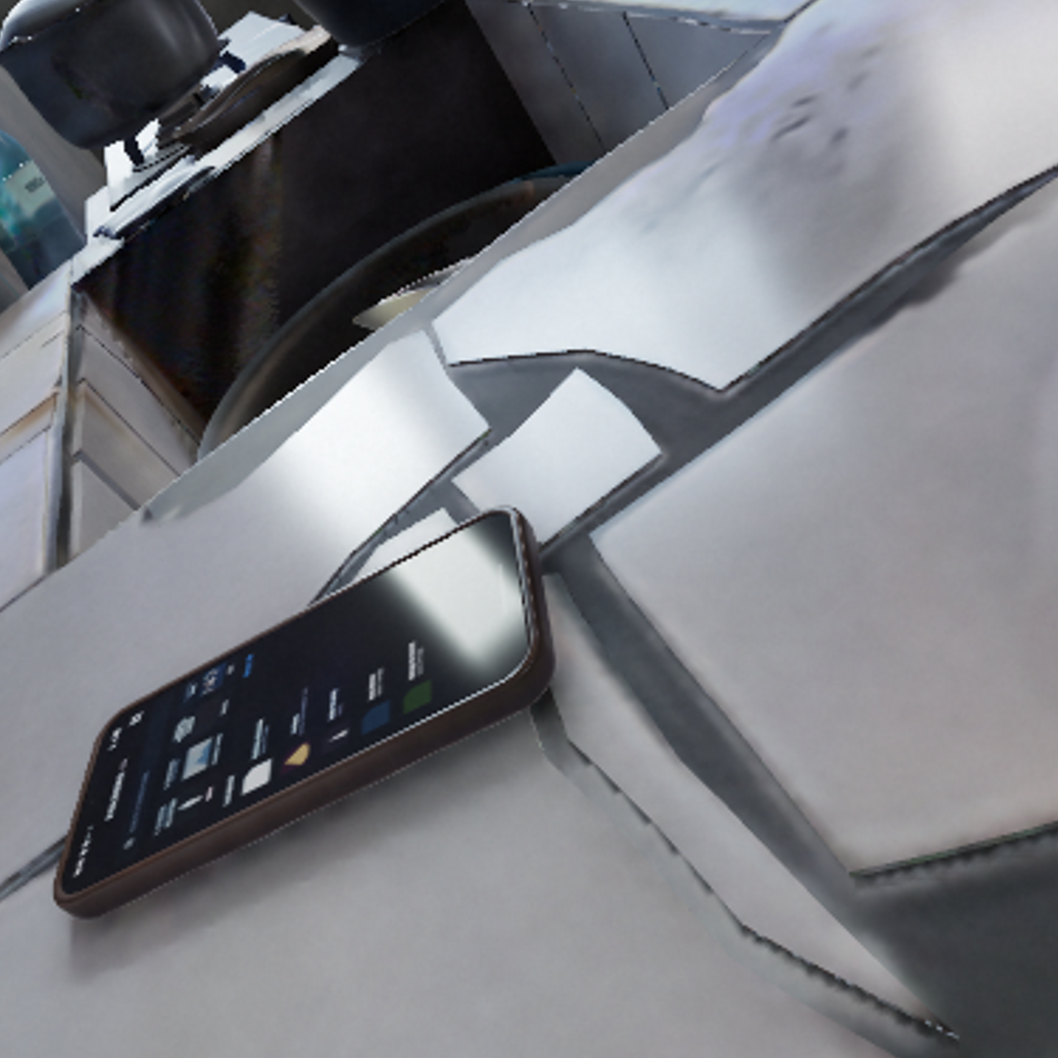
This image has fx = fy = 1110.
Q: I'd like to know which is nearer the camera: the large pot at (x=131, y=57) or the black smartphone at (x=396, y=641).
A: black smartphone
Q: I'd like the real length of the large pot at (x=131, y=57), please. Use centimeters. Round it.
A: 23
